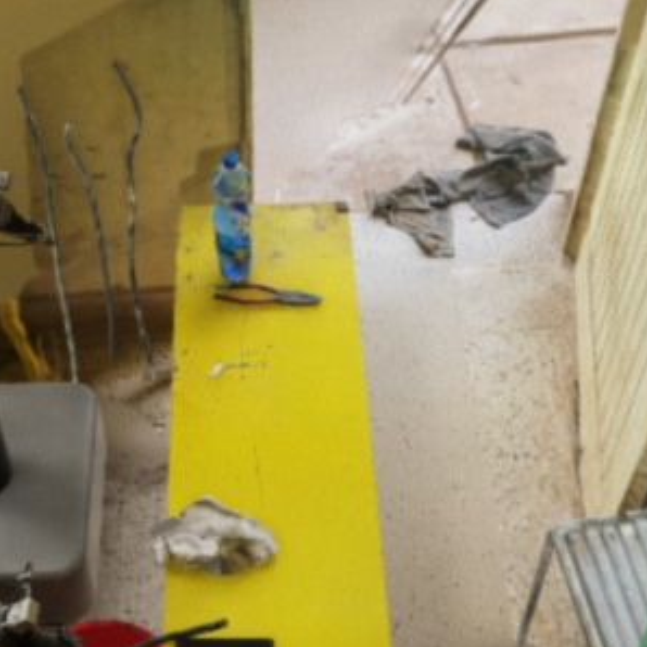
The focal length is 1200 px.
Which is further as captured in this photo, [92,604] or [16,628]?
[92,604]

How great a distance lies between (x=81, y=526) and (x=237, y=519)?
486 millimetres

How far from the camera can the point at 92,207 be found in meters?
2.81

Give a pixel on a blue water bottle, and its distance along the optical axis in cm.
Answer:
(237,244), 234.8 cm

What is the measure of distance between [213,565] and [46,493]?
577 mm

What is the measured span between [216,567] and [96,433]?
0.66 m

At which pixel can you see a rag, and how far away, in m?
(207,546), 1.994 m

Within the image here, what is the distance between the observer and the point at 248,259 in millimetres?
2399

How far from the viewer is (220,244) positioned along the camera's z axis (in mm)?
2358

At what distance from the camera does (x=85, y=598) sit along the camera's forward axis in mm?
2443

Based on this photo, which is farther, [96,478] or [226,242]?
[96,478]

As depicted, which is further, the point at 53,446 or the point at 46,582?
the point at 53,446

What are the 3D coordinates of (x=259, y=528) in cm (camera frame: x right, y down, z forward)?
(-10.9, 34.8, 205.7)

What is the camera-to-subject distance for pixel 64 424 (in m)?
2.55

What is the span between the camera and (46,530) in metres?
2.38

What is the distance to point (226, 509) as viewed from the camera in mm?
2082

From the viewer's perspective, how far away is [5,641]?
186.6 centimetres

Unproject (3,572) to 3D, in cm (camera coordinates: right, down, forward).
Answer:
(-62.3, 48.4, 232.6)

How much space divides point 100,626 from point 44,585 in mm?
190
